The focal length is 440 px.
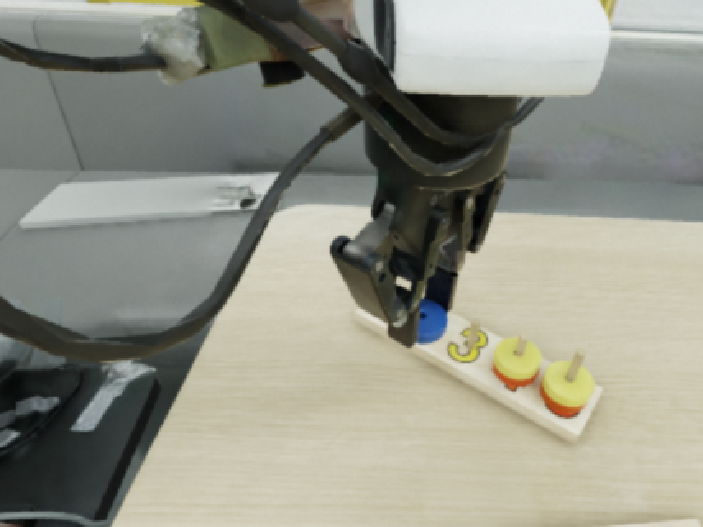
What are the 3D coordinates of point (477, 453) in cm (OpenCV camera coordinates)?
(9.2, 13.8, 29.4)

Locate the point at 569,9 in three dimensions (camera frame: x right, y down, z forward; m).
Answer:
(0.064, -0.072, 0.128)

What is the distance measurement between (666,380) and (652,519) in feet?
0.423

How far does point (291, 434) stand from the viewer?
0.325 meters

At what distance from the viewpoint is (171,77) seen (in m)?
0.219

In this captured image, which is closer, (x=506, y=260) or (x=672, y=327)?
(x=672, y=327)

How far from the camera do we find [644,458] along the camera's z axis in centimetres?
27.4

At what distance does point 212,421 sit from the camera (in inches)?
13.44

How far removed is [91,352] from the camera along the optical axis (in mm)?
89

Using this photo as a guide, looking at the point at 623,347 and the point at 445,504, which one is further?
the point at 623,347

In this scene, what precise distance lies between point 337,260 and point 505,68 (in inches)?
4.83

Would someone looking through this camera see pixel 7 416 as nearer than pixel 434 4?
No

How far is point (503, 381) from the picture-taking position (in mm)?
324

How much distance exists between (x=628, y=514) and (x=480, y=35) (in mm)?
295

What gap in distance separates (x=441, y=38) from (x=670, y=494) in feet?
1.039

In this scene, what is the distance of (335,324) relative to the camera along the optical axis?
0.412 m

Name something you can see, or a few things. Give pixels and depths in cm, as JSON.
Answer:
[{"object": "flat white box", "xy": [160, 194], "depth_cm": 108.7}]

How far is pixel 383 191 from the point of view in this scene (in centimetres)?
22.4
